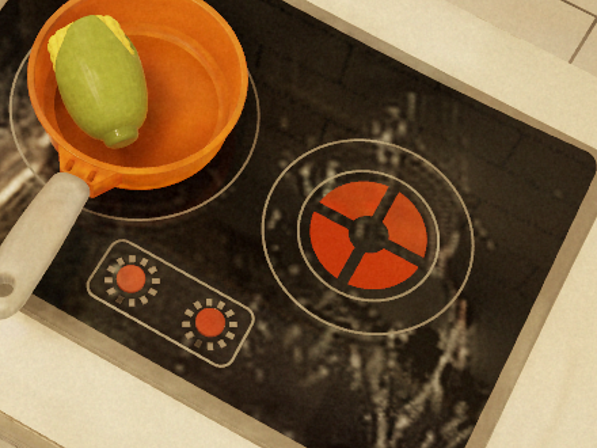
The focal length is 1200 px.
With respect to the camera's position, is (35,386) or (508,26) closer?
(35,386)

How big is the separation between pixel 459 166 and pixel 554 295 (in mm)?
68

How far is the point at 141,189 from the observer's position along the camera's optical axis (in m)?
0.493

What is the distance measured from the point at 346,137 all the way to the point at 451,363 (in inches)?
4.25

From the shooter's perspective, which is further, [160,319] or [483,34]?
[483,34]

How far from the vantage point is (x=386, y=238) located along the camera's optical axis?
19.80 inches

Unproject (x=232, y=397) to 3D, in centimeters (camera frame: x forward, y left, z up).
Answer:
(46.3, 2.5, -6.7)

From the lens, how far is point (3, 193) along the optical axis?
0.485m

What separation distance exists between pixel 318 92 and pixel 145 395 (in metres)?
0.156

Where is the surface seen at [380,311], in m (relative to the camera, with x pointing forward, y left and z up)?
(0.488, -0.033, -0.036)

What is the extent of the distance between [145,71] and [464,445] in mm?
207

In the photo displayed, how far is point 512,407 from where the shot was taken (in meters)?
0.483

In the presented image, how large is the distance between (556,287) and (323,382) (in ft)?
0.357

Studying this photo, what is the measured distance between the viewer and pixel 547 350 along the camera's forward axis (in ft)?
1.628

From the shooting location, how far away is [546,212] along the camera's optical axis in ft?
1.705

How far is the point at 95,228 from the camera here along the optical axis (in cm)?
48.5

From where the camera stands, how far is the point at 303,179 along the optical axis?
509 mm

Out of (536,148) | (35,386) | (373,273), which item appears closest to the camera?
(35,386)

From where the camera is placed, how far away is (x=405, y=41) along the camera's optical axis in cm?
55.2

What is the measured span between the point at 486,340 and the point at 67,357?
169 mm

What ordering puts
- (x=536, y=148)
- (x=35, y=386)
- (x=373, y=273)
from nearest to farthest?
(x=35, y=386)
(x=373, y=273)
(x=536, y=148)

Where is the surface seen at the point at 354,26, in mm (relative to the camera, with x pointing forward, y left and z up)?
(547, -25, 88)
